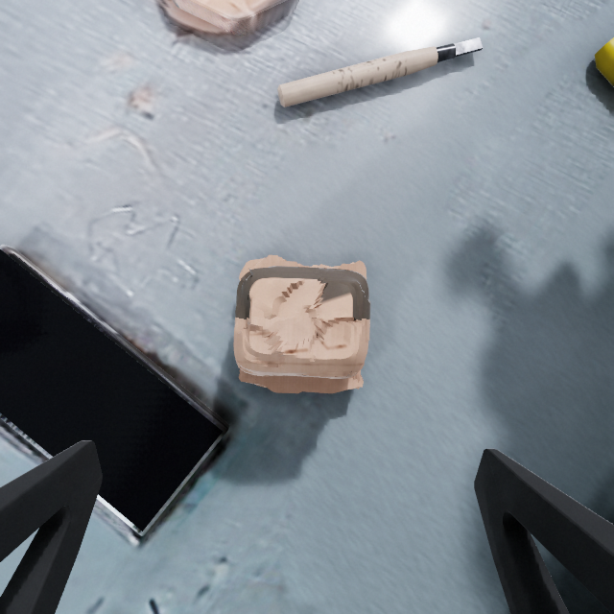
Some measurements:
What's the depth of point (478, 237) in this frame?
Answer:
The estimated depth of point (478, 237) from the camera is 0.249m.
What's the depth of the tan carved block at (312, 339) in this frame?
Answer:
The estimated depth of the tan carved block at (312, 339) from the camera is 0.157m.
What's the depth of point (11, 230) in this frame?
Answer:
The estimated depth of point (11, 230) from the camera is 0.242m.
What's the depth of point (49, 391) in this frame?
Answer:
The estimated depth of point (49, 391) from the camera is 0.225m.
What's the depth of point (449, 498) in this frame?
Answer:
The estimated depth of point (449, 498) from the camera is 0.236m.
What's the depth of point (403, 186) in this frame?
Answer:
The estimated depth of point (403, 186) from the camera is 0.250m.
